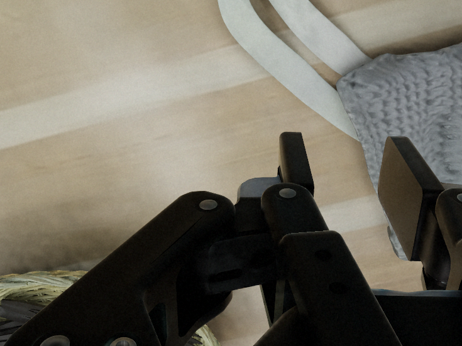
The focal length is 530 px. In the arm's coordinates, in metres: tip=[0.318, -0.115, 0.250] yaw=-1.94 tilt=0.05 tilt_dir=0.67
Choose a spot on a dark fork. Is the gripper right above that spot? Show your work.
Dark fork: pixel (26, 306)
Going straight down, the gripper lands at: (307, 44)
Gap right in the picture ≈ -0.206 m
Gap up in the picture ≈ -0.214 m
Picture right, in the arm's axes = (cos(yaw), sin(yaw)) = (cos(-1.94), sin(-1.94)) = (-0.361, -0.933)
Picture up, in the arm's axes = (-sin(yaw), cos(yaw)) = (0.933, -0.361)
Move = gap right × picture right + gap up × picture up = -0.206 × (-0.361, -0.933) + (-0.214) × (0.933, -0.361) = (-0.125, 0.269) m
New position = tip + move = (0.318, -0.115) + (-0.125, 0.269) = (0.193, 0.154) m
Distance to move = √((-0.125)² + 0.269²) = 0.297 m
Lined up (within 0.02 m)? 0.297 ≥ 0.02, so no
